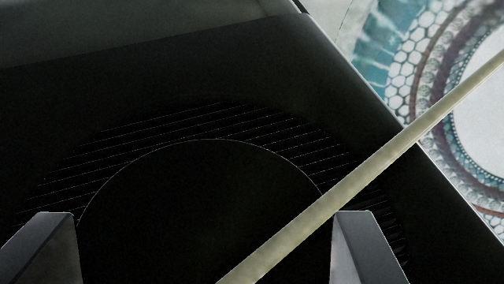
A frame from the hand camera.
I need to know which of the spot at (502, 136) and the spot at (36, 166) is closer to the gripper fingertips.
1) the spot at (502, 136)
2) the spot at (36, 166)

2

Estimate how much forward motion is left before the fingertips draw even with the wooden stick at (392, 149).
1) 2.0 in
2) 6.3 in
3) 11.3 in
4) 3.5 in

1

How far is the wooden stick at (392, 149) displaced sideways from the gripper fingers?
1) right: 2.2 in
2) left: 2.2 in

1

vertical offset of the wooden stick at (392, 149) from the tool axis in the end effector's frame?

up: 0.1 in

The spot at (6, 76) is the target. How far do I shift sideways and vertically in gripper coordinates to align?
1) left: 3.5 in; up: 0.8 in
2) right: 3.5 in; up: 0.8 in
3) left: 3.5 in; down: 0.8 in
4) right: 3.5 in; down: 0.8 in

1

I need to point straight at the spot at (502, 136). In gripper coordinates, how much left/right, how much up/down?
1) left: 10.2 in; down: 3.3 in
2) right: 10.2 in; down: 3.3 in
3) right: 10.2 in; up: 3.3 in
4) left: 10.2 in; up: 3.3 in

2

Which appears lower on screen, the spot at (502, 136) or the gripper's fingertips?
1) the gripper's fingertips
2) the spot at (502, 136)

1

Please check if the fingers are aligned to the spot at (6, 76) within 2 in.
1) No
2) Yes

1

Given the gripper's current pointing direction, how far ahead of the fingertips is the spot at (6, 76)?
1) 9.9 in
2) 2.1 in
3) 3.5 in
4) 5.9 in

3

